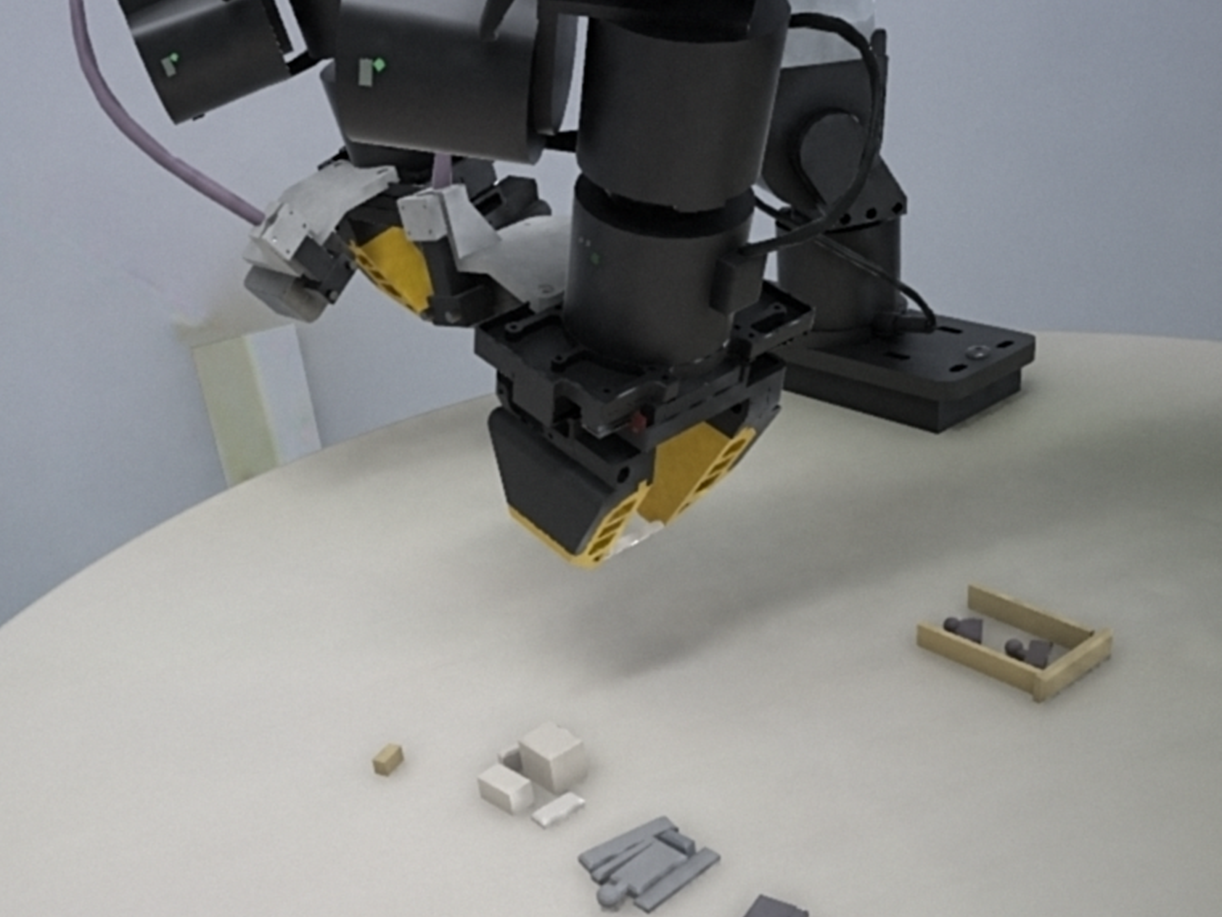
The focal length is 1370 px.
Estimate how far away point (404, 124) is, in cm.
41.0
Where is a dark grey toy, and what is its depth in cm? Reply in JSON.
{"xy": [653, 859], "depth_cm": 44.2}
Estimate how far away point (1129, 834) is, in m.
0.42
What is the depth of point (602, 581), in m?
0.61
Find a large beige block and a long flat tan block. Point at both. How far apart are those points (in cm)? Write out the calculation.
Large beige block: at (545, 755), depth ≈ 48.0 cm
Long flat tan block: at (1025, 613), depth ≈ 51.7 cm
Offset across the image ≈ 19.0 cm
Depth offset = 51.7 − 48.0 = 3.7 cm
Total distance = √(offset across the image² + depth offset²) = √(19.0² + 3.7²) = 19.4 cm
